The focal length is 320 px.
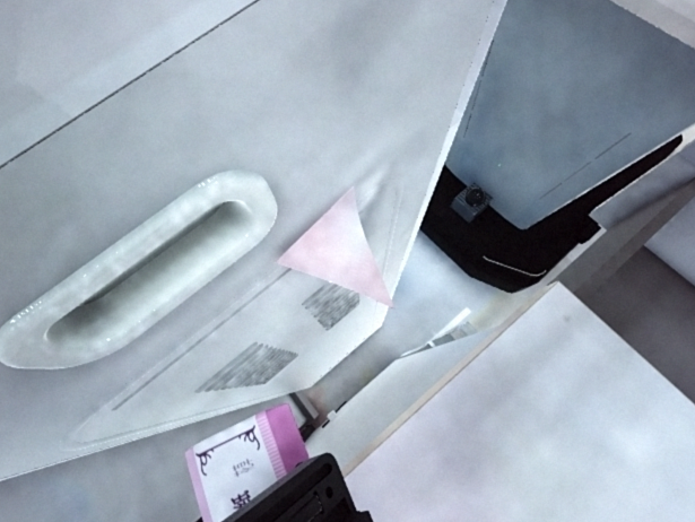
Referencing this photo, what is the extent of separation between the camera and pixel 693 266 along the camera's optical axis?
0.352 metres

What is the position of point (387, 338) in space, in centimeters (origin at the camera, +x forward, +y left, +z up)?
(92.4, -11.2, -22.7)

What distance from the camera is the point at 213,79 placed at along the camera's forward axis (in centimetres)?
6.7

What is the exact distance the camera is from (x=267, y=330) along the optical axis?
0.217 metres

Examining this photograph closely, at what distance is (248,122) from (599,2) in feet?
1.976

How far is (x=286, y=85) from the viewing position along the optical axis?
0.080 m

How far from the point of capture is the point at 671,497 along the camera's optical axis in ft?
0.539

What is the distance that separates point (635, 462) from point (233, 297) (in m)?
0.226

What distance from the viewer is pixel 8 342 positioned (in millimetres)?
75

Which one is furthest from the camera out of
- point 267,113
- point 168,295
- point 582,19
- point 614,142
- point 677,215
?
point 614,142

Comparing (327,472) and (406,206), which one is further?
(406,206)

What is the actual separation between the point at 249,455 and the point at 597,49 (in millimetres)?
662

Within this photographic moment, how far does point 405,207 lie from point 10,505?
0.884 ft

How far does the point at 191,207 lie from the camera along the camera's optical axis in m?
0.084

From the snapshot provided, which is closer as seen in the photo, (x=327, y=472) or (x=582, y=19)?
(x=327, y=472)

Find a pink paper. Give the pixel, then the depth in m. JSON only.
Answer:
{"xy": [328, 251], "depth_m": 0.152}

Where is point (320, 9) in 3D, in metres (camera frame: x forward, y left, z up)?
(0.072, 0.006, 0.054)

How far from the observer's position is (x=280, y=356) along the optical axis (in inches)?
11.99
